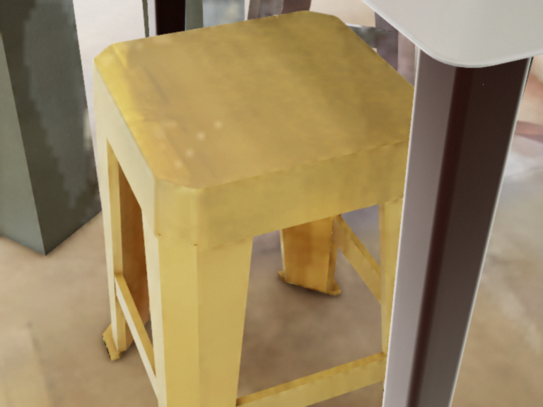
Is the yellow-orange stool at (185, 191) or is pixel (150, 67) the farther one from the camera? pixel (150, 67)
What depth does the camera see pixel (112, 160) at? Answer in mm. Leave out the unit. 959
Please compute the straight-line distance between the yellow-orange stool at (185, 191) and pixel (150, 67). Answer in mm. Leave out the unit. 223
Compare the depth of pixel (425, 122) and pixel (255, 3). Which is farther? pixel (255, 3)
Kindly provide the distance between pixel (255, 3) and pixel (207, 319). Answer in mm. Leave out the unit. 1024
